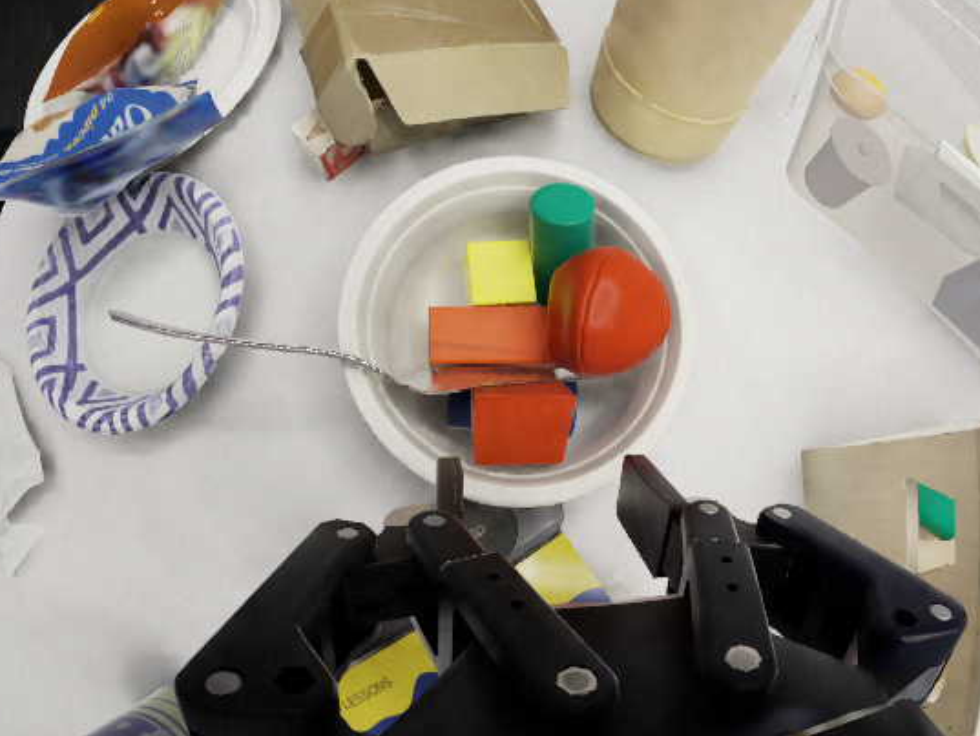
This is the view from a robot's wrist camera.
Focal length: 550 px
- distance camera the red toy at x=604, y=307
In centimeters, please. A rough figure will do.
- 21cm or so.
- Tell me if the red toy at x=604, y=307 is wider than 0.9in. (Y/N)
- Y
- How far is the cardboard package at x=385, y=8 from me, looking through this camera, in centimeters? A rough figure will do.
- I'd estimate 25cm.
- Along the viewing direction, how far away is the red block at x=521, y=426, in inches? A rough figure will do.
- 8in.
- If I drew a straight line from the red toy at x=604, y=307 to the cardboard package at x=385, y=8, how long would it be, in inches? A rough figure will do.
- I get 8in.
